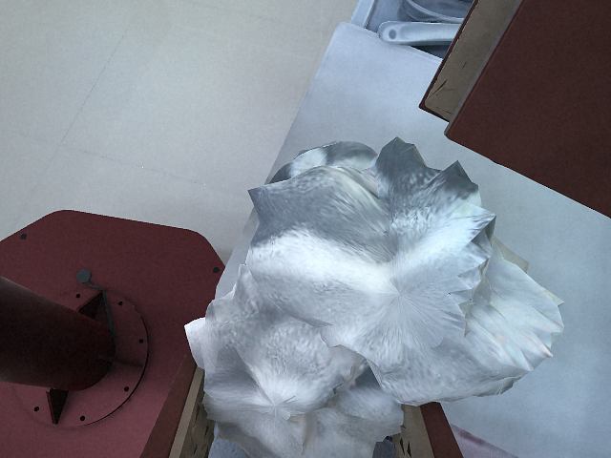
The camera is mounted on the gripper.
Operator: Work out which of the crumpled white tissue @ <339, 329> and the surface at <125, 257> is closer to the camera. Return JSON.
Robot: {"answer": "crumpled white tissue @ <339, 329>"}
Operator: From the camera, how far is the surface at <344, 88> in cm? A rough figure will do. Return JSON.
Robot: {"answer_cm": 36}
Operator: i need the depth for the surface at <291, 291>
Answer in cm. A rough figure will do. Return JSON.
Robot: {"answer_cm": 9}
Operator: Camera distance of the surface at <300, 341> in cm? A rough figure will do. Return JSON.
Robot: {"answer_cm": 10}
